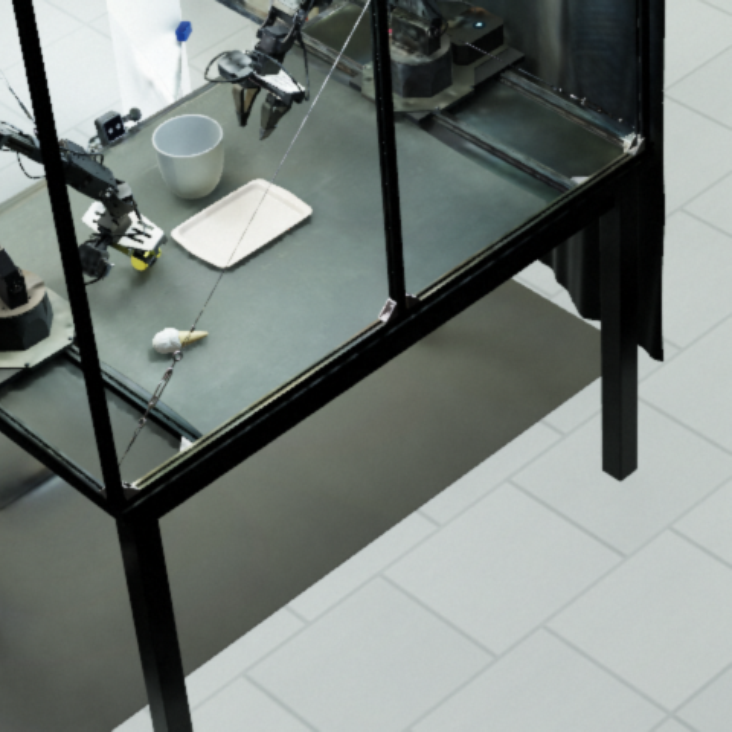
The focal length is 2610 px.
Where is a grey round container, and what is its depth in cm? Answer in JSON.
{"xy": [185, 157], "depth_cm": 449.5}
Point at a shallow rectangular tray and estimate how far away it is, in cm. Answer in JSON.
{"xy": [208, 226], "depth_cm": 452.0}
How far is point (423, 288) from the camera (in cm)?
431.3
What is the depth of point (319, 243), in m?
4.460
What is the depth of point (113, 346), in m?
4.307
